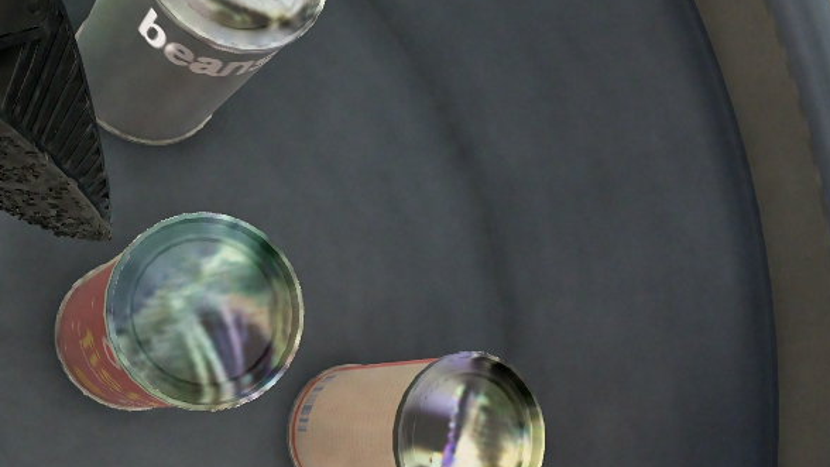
[request] In 3D, how far are the fingertips from the small can at [202, 326]?
a) 79 mm
b) 20 mm
c) 50 mm
d) 32 mm
[reply] c
[request] How far left/right must the TCP travel to sit in line with point [628, 464]?
a) left 128 mm
b) right 128 mm
[reply] b
[request] Question for the scene: gripper goes 200 mm ahead in its facing direction — is point [628, 464] still beyond it?
a) Yes
b) No
[reply] b
[request] Please report the up or down distance, in the wrist camera image, between the gripper's pointing line and point [628, 464]. (Unit: millimeters)
[reply] down 12 mm
